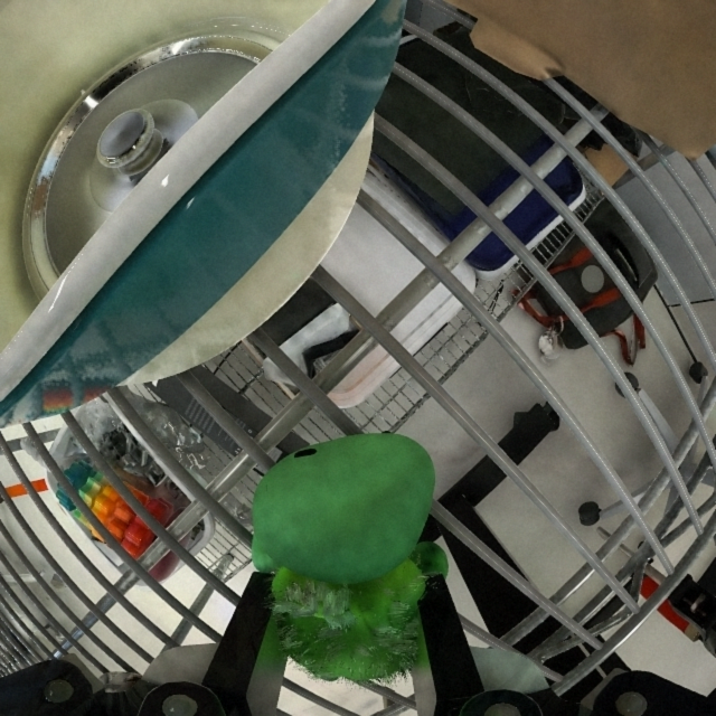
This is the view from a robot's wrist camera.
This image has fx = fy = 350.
[INFO] point-to-point distance the green plush toy at <360, 487>–the spot at <488, 263>: 47.5cm.
[INFO] d(the spot at <37, 147>, the spot at <288, 307>): 35.5cm.
[INFO] measured distance the spot at <524, 591> to the spot at <691, 480>: 10.4cm.
